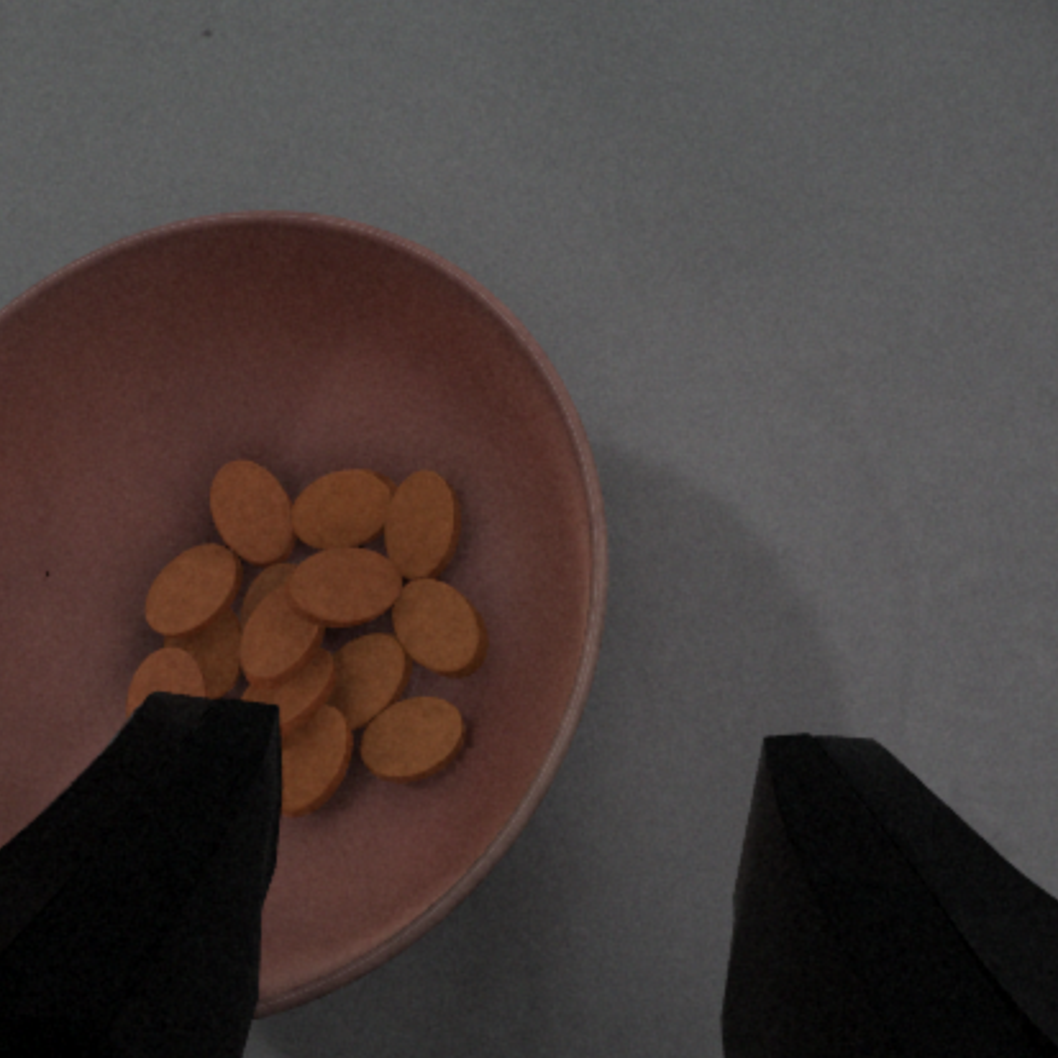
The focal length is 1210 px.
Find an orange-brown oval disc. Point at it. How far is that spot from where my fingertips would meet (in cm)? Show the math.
Where the fingertips would meet: at (513, 803), depth ≈ 12.3 cm
Orange-brown oval disc: at (216, 644), depth ≈ 24.0 cm
Ahead = object depth - fingertip depth = 24.0 - 12.3 = 11.7 cm
Right of the fingertips ≈ -6.3 cm
Down from the fingertips ≈ -0.7 cm
Straight-line distance = sqrt(ahead^2 + right^2 + down^2) = sqrt(11.7^2 + (-6.3)^2 + (-0.7)^2) = 13.3 cm
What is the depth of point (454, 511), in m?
0.231
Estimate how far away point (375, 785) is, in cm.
22.8
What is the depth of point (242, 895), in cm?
9.8
